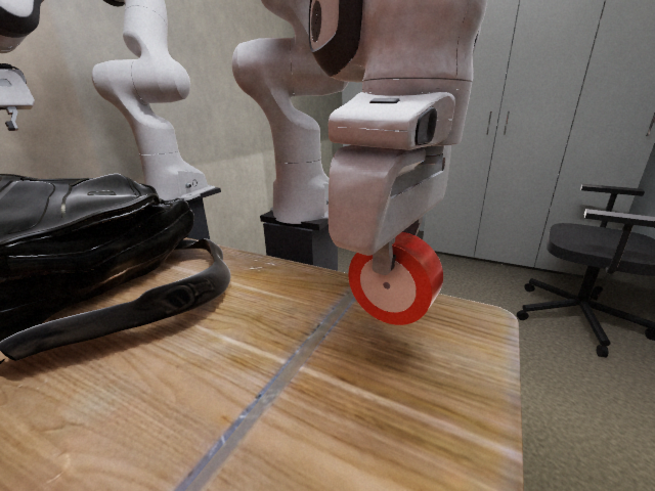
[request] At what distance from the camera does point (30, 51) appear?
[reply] approximately 1.040 m
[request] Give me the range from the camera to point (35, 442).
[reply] approximately 0.271 m
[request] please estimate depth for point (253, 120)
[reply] approximately 2.000 m
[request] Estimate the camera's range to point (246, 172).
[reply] approximately 2.017 m
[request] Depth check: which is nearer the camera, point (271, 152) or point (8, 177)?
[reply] point (8, 177)
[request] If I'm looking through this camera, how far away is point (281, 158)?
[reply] approximately 0.714 m
